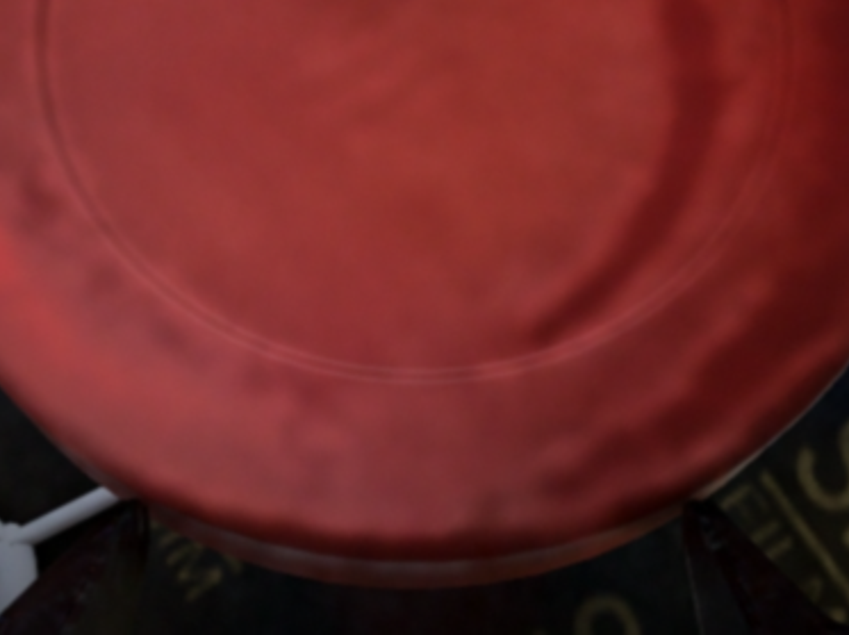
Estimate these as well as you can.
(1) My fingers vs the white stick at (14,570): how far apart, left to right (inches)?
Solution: left 4.4
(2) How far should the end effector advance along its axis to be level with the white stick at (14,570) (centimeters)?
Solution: 18.1
